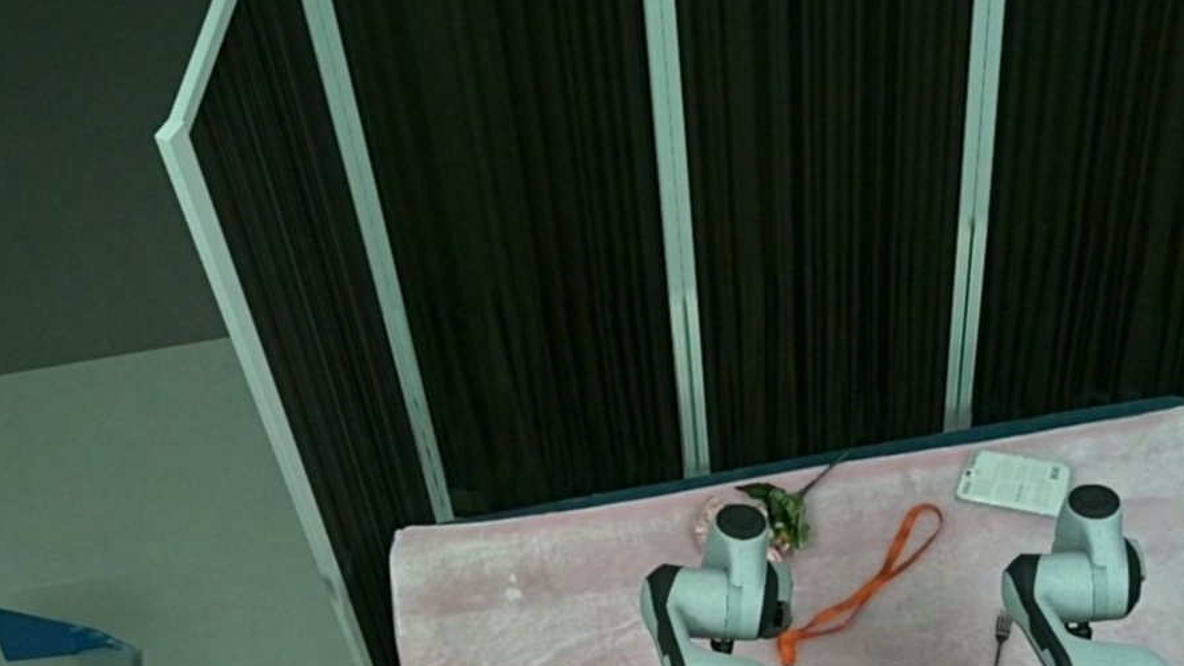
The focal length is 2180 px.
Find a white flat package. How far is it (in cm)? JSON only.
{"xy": [986, 471], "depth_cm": 371.9}
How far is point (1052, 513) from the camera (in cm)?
366.5
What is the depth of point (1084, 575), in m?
2.89
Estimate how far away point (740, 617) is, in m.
2.91
